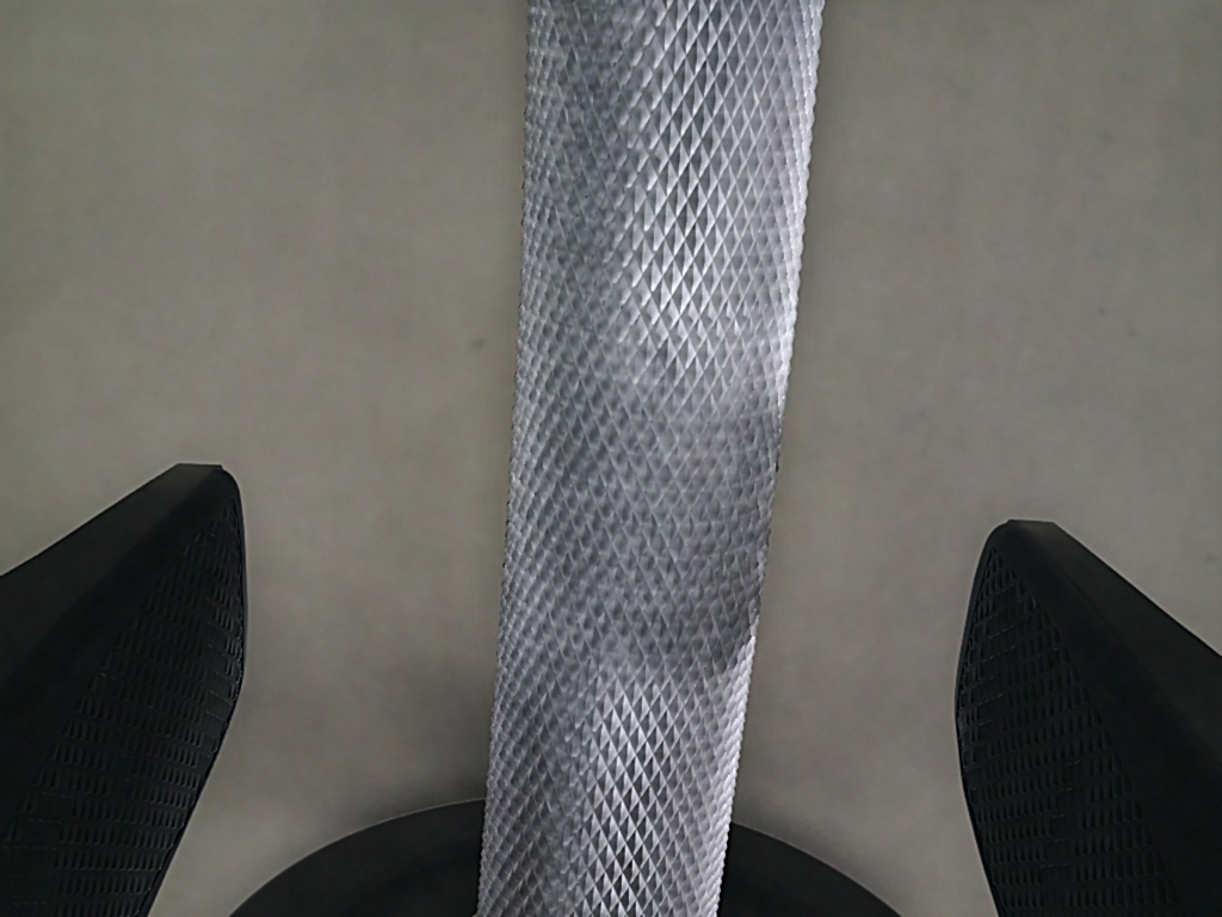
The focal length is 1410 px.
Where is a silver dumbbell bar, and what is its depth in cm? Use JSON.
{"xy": [698, 231], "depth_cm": 11.6}
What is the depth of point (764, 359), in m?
0.123
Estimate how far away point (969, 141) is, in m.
0.170
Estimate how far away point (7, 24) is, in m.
0.171
